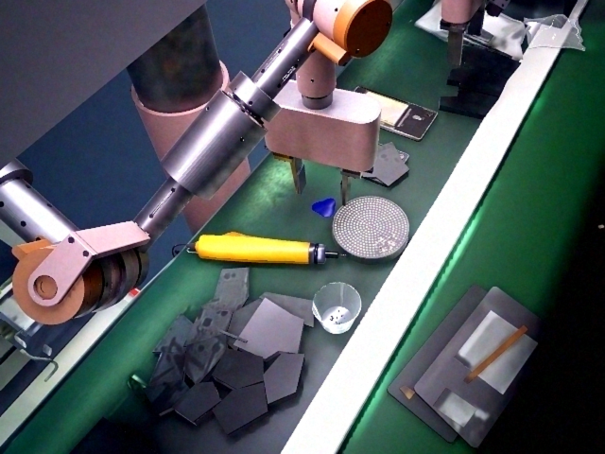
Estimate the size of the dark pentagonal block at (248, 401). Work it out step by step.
Actual span ~ 6.5 cm
Edges: (218, 419), (265, 392)
Span in pixels = sqrt((265 - 218)**2 + (419 - 392)**2) = 54 px
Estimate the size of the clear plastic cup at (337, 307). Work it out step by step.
Actual span ~ 6.2 cm
Edges: (319, 289), (353, 322)
Span in pixels = sqrt((353 - 319)**2 + (322 - 289)**2) = 47 px
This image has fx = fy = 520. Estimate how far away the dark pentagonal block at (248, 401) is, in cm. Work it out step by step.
Depth = focal length * actual span / span in pixels = 520 * 6.5 / 54 = 62.6 cm
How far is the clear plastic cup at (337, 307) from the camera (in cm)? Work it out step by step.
Depth = focal length * actual span / span in pixels = 520 * 6.2 / 47 = 68.6 cm
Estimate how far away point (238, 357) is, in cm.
67.3
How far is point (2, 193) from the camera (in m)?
0.465
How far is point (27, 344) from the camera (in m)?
0.677
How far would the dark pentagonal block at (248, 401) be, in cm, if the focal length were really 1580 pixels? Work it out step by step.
Depth = focal length * actual span / span in pixels = 1580 * 6.5 / 54 = 190.2 cm
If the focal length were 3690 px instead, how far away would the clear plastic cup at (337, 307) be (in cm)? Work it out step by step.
Depth = focal length * actual span / span in pixels = 3690 * 6.2 / 47 = 486.8 cm
